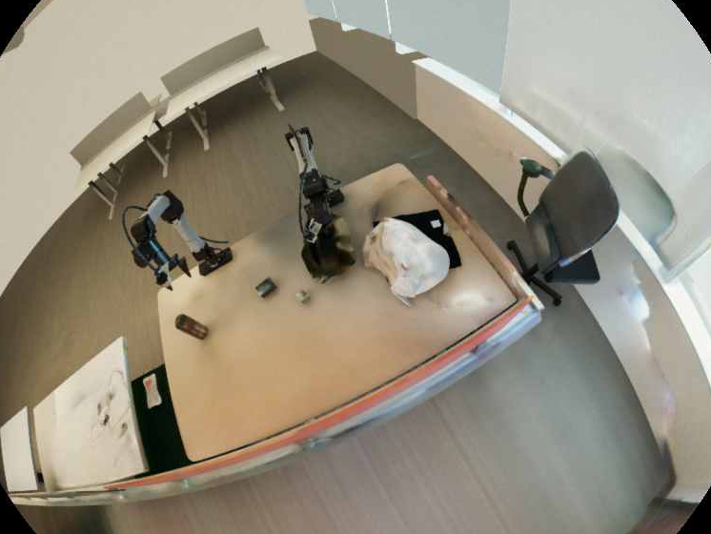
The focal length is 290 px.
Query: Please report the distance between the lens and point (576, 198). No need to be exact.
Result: About 98 centimeters.
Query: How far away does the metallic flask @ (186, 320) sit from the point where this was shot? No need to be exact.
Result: About 102 centimeters.
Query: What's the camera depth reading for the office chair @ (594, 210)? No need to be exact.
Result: About 87 centimeters.
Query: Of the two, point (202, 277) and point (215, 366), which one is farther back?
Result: Point (202, 277).
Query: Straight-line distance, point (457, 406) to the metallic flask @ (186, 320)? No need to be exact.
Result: About 151 centimeters.
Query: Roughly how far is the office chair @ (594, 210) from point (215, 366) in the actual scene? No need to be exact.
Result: About 172 centimeters.
